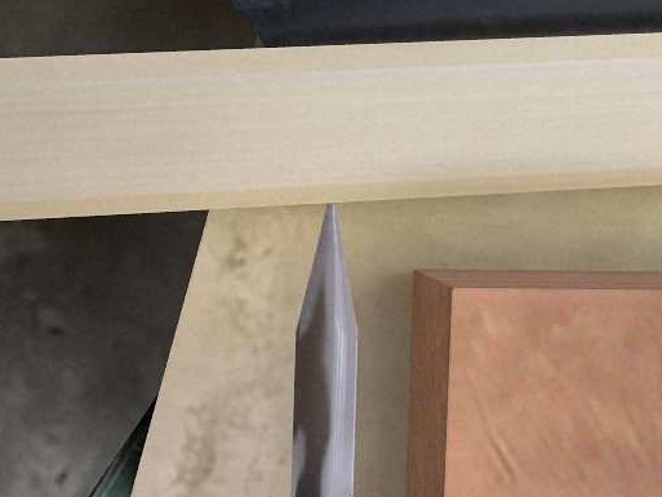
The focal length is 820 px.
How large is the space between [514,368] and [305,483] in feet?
0.166

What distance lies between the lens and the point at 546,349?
0.453 feet

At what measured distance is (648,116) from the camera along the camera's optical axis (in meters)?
0.143

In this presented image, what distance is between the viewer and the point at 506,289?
13.6 centimetres

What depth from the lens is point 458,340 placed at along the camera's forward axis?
0.136 metres

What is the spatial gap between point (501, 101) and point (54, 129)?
71 millimetres

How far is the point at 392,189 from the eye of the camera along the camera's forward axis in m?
0.158

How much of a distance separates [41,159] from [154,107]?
0.080ft

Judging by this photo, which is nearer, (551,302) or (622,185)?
(551,302)

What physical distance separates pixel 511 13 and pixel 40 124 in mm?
78

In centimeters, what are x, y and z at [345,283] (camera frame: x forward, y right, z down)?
(10.1, 0.2, 0.4)

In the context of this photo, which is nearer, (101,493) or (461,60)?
(461,60)

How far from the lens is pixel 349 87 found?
12.5cm

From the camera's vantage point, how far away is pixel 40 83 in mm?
116

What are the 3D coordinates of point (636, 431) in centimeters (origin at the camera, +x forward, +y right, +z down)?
(14.1, 5.2, 3.1)

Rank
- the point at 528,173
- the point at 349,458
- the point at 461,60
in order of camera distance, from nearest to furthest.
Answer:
the point at 349,458 < the point at 461,60 < the point at 528,173

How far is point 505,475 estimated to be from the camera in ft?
0.456
